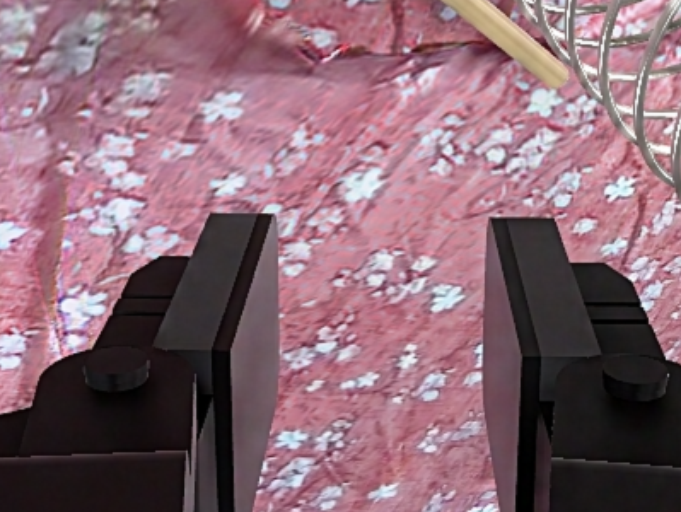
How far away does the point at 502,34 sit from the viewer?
36.2 cm

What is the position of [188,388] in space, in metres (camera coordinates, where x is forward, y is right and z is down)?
(0.113, -0.012, 0.010)

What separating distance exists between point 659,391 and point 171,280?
5.4 centimetres

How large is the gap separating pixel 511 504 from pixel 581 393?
2.1 centimetres

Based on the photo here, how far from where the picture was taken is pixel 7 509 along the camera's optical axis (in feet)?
0.286

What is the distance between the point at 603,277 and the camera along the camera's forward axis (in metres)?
0.147

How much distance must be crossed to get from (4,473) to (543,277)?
2.40 inches

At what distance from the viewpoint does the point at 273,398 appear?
0.158m

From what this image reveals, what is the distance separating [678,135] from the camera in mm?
237

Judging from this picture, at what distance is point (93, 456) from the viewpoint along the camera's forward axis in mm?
93

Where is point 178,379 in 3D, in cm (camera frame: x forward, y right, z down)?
(11.4, -1.2, 1.0)

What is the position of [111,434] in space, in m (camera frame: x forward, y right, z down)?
(0.106, -0.016, 0.013)

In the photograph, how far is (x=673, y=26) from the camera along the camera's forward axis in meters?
0.313

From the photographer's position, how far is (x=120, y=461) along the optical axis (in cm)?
9.2

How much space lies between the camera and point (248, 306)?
0.133 meters
